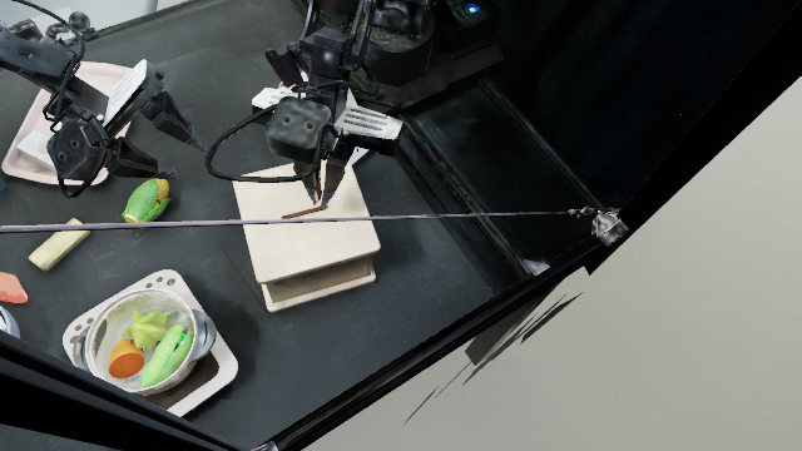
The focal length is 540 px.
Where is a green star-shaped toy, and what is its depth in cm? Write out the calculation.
Position in the image: (143, 338)
Endpoints: (136, 346), (154, 312)
Apparent size = sqrt((154 - 136)**2 + (346 - 312)**2) = 38 px
True size ~ 4.3 cm
Depth = focal length * true size / apparent size = 540 * 4.3 / 38 = 61.1 cm
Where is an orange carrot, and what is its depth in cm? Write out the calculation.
Position in the image: (125, 356)
Endpoints: (126, 338), (126, 378)
Apparent size = 378 - 338 = 40 px
True size ~ 4.6 cm
Depth = focal length * true size / apparent size = 540 * 4.6 / 40 = 62.1 cm
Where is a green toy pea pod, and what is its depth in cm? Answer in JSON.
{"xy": [164, 351], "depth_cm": 61.3}
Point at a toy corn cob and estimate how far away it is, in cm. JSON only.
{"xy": [140, 199], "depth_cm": 72.7}
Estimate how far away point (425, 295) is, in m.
0.748
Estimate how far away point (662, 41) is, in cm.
60.1
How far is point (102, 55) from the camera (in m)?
0.891
